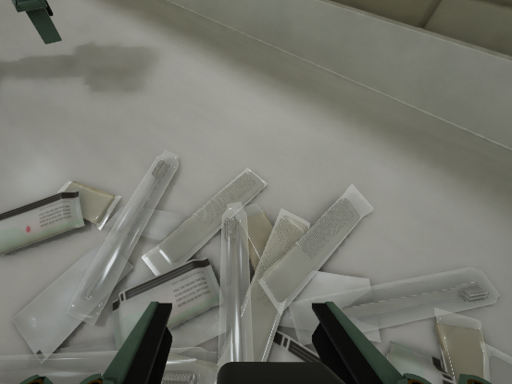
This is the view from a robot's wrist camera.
> How should I move, left or right, to get my gripper in line with the wrapped cream comb @ (171, 256)?
Left
> How far forward of the tool tip is the clear wrapped toothbrush @ (237, 305), along the tool axis?
5.4 centimeters
> How far ahead of your fingertips is the white sachet @ (52, 328), counting only the way the gripper faces?
5.9 centimeters
> How much approach distance remains between the fingertips and the wrapped cream comb @ (171, 256)?
9.4 centimeters
> What's the approach-axis offset to point (504, 323) from the fingertips?
6.9 centimeters
> To line the hand up with the white sachet @ (52, 328), how far left or right, and how far up or down?
Left 15.6 centimeters, down 5.5 centimeters
> Looking at this frame, how far are the fingertips from point (20, 253)?
24.2 centimeters
> To center the gripper on point (504, 323), go left or right?
Right
